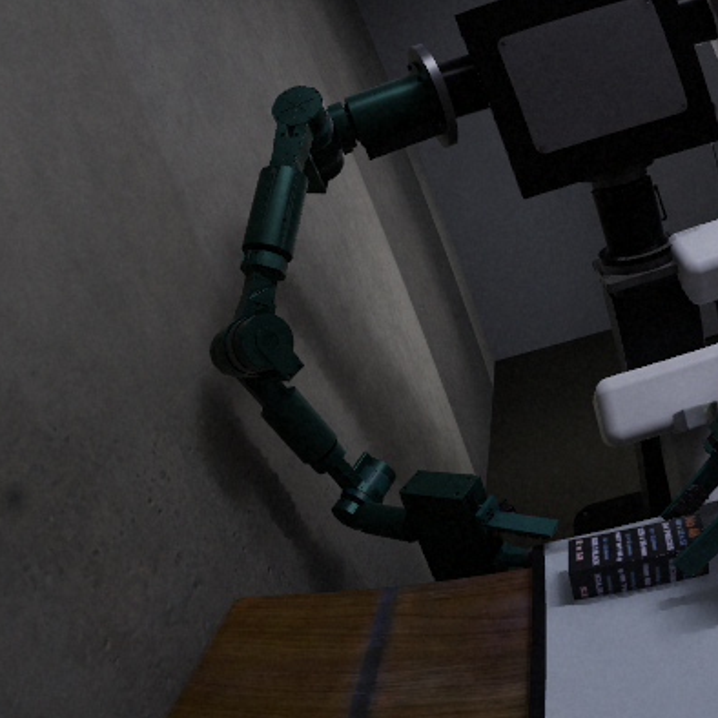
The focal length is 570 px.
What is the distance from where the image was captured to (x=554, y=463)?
2.117 metres

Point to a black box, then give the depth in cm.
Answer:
[615,551], 46.0 cm

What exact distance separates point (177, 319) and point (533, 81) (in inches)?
23.00

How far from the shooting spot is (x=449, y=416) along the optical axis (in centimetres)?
190.6

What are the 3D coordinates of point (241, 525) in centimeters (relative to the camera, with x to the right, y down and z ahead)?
(-15.7, 22.7, 73.6)

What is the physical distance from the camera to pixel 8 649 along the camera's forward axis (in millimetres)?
377

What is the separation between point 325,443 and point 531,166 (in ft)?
1.562

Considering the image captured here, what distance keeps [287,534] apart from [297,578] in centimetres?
7.1

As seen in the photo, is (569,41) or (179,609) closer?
(179,609)

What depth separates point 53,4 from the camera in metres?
0.587

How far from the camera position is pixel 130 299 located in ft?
2.121

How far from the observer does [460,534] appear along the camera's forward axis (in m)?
0.615

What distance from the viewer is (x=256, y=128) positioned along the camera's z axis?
109.2 cm

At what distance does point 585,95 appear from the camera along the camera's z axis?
2.238 feet

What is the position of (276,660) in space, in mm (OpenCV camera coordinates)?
(-87, 328, 554)

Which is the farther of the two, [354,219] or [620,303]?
[354,219]

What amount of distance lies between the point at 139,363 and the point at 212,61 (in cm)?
68.3

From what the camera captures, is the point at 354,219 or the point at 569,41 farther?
the point at 354,219
